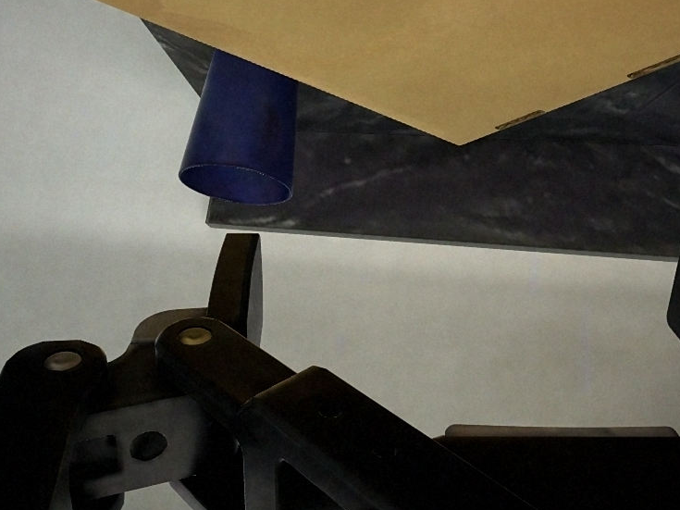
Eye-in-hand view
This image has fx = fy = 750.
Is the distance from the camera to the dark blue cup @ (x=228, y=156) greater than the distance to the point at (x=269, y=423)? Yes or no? Yes
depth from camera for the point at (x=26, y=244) 75.2 cm
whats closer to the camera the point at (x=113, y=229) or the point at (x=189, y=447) The point at (x=189, y=447)
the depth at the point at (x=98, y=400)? 10.6 cm
